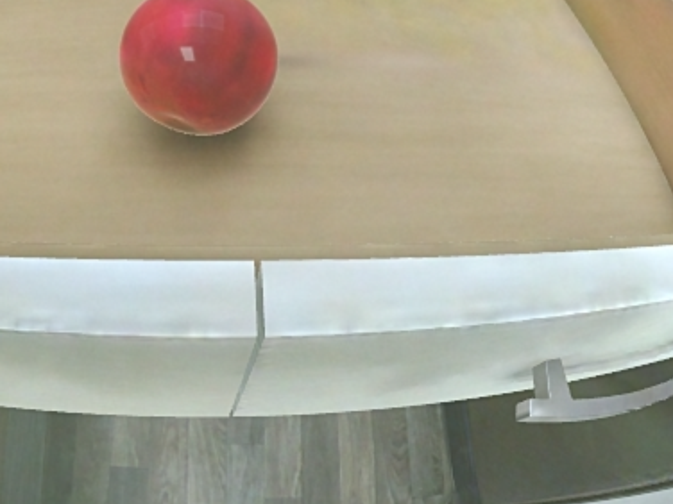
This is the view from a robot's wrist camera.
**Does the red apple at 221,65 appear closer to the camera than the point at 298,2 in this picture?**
yes

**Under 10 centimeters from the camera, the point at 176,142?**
no

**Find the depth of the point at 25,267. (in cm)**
10.8 centimeters

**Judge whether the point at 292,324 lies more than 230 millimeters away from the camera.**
no

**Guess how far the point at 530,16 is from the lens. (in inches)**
15.6 inches

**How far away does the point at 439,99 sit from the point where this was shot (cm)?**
31.8 centimeters

